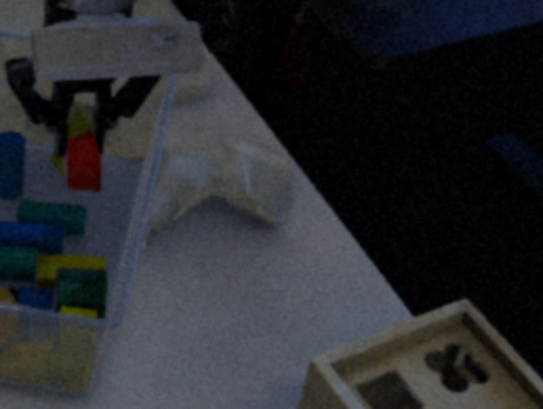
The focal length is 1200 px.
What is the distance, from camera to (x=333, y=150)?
243.4cm

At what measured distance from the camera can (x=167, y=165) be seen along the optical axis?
1094 millimetres

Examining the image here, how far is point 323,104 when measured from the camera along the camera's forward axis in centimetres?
254.2

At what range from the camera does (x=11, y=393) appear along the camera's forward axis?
0.953 meters

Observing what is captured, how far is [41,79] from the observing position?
2.961ft

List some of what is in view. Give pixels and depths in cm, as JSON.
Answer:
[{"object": "red block", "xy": [89, 167], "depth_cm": 107.4}]

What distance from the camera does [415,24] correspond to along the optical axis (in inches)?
45.60

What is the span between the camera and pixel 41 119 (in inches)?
40.88
